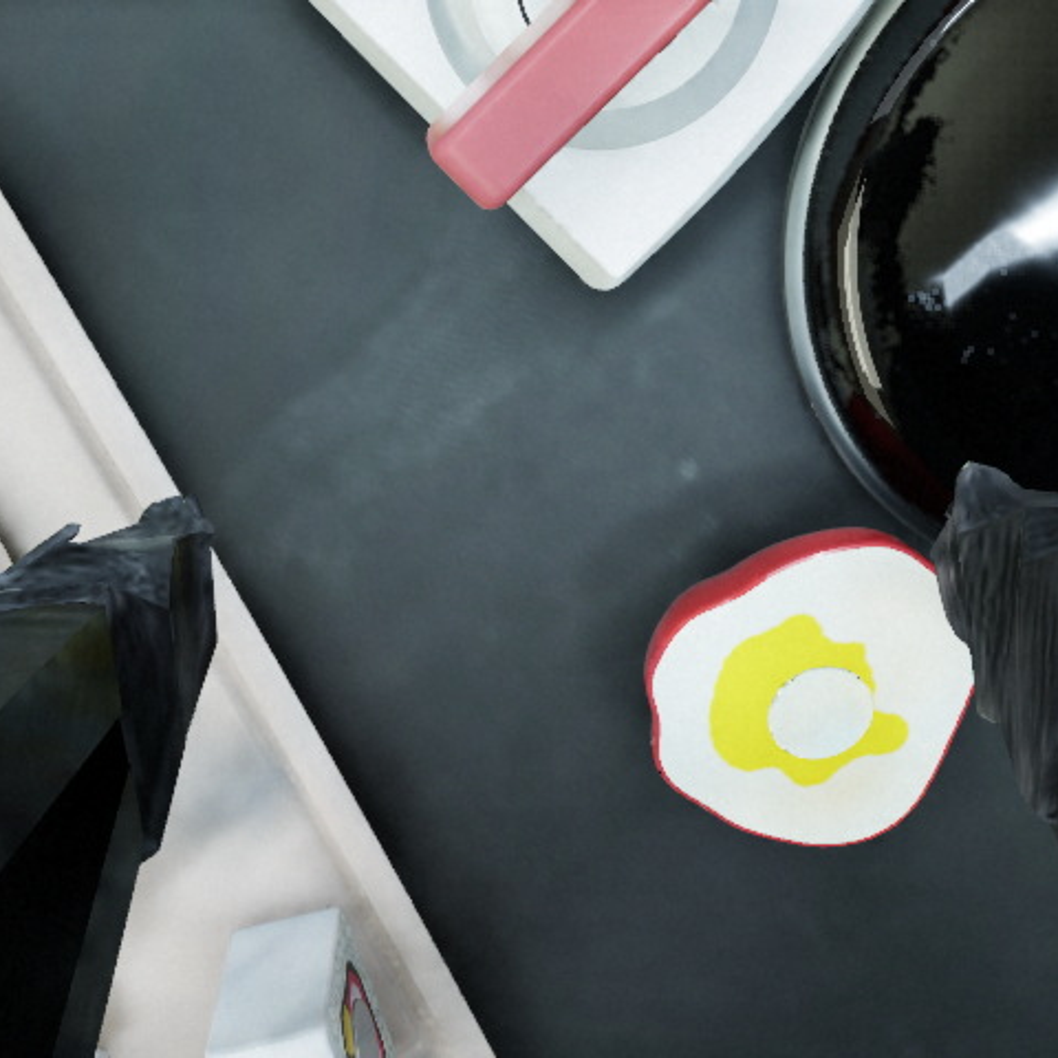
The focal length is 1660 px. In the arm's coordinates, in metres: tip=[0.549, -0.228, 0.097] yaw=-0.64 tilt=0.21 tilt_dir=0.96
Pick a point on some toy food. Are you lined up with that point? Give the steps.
Toy food: at (785, 748)
Where the gripper would land: (532, 226)
Gap right in the image: about 0.040 m
Gap up in the image: about -0.081 m
Image right, in the arm's axes = (cos(yaw), sin(yaw)) = (cos(-0.64), sin(-0.64)) = (0.802, -0.597)
Image up, in the arm's axes = (-sin(yaw), cos(yaw)) = (0.597, 0.802)
Move = gap right * image right + gap up * image up = 0.040 * (0.802, -0.597) + (-0.081) * (0.597, 0.802) = (-0.016, -0.089) m
New position = tip + move = (0.549, -0.228) + (-0.016, -0.089) = (0.533, -0.317) m
Length of the move = sqrt((-0.016)^2 + (-0.089)^2) = 0.090 m
Lined up (within 0.02 m)? 0.090 >= 0.02, so no
